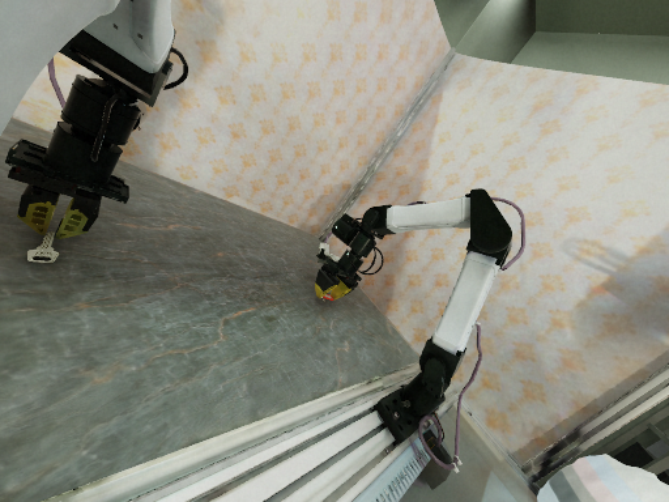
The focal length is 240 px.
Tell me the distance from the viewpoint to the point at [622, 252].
57.1 centimeters
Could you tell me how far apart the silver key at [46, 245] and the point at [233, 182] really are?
56.5 centimeters
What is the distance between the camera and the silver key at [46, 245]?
30.3 centimeters
